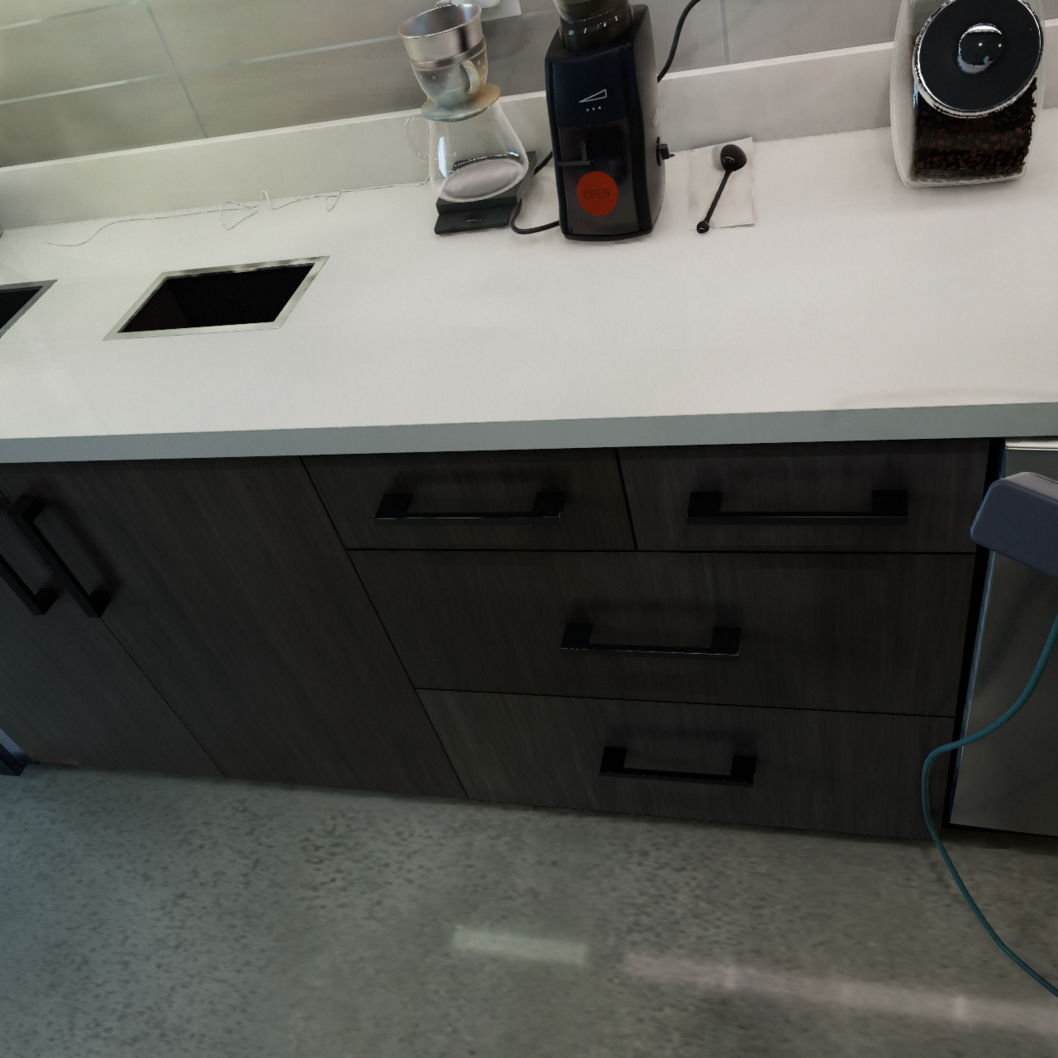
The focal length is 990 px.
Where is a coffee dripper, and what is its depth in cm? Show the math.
Position in the image: (436, 62)
Edge pixels: (435, 7), (466, 116)
Size in pixels = √((466 − 435)² + (116 − 7)²) = 113 px
Real size ≈ 15.2 cm
Distance from the camera = focal length × real size / size in pixels = 990 × 15.2 / 113 = 133.2 cm
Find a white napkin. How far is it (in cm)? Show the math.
Position in the image: (724, 215)
Edge pixels: (689, 184), (753, 182)
Size in pixels = √((753 − 689)² + (184 − 182)²) = 64 px
Real size ≈ 8.6 cm
Distance from the camera = focal length × real size / size in pixels = 990 × 8.6 / 64 = 133.0 cm
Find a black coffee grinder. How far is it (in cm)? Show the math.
Position in the image: (588, 121)
Edge pixels: (548, 124), (659, 112)
Size in pixels = √((659 − 548)² + (124 − 112)²) = 112 px
Real size ≈ 13.6 cm
Distance from the camera = focal length × real size / size in pixels = 990 × 13.6 / 112 = 120.2 cm
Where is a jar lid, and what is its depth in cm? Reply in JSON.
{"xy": [987, 55], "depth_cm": 102.5}
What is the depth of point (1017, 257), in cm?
104.1
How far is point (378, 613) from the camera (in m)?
1.348
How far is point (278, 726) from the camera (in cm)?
163.7
